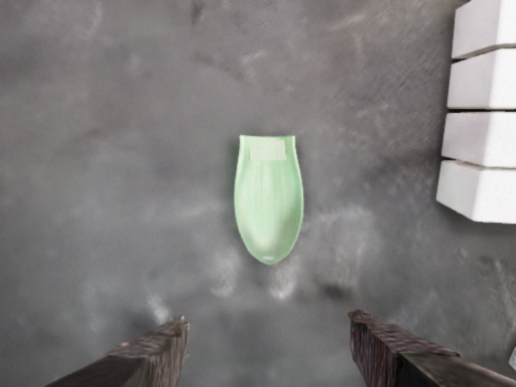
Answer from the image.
The arm brings its fingertips to the point at (440,30) by translating the gripper 8.1 cm right, 8.9 cm up and 9.2 cm forward.
Relative to the gripper, the point at (187,283) is on the left.
Lining the jaws up with the point at (12,210) requires a translation of 13.0 cm left and 0.3 cm up.
The husk leaf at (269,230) is located 7.6 cm from the end effector's fingertips.
